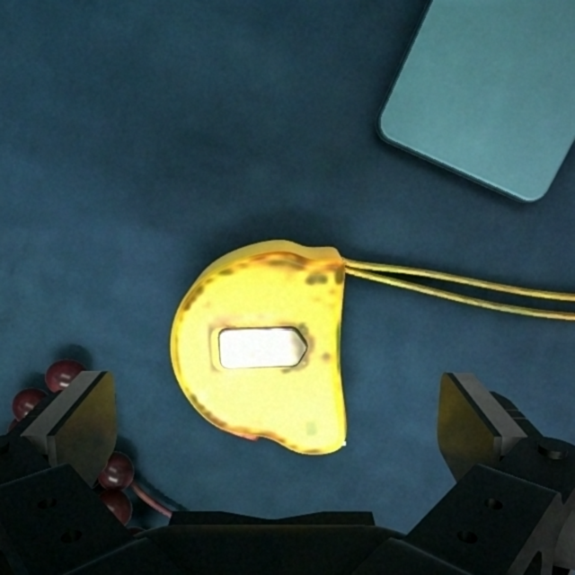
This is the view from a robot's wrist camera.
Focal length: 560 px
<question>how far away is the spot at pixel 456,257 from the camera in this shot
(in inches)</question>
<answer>9.0 in</answer>
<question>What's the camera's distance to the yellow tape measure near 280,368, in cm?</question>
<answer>20.2 cm</answer>
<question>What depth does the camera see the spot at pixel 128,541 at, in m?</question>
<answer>0.069 m</answer>
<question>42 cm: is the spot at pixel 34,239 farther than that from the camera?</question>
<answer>no</answer>
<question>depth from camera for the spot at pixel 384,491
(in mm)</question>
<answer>252 mm</answer>
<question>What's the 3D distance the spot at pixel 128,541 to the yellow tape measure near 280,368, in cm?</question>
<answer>13.5 cm</answer>
